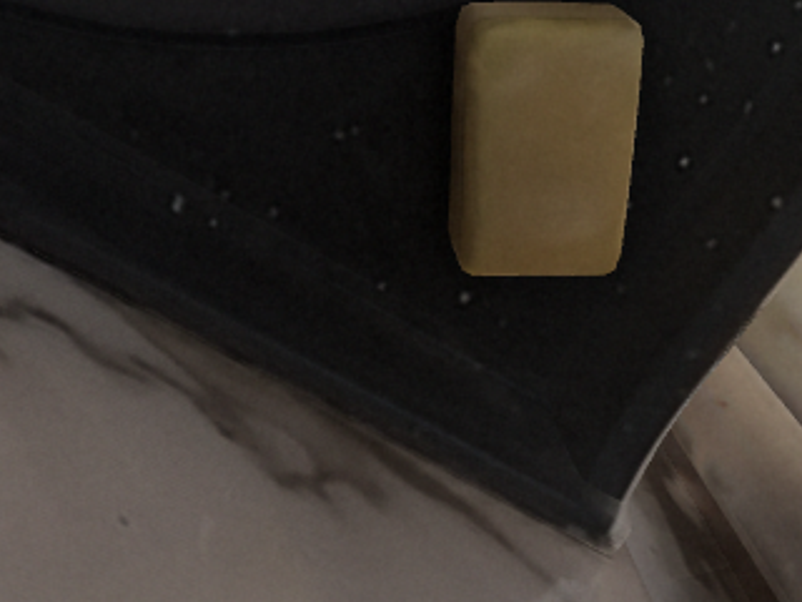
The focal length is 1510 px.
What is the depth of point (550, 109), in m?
0.400
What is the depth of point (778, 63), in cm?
42.9
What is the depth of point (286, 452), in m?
0.390
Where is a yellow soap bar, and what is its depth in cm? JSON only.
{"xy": [567, 79], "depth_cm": 39.7}
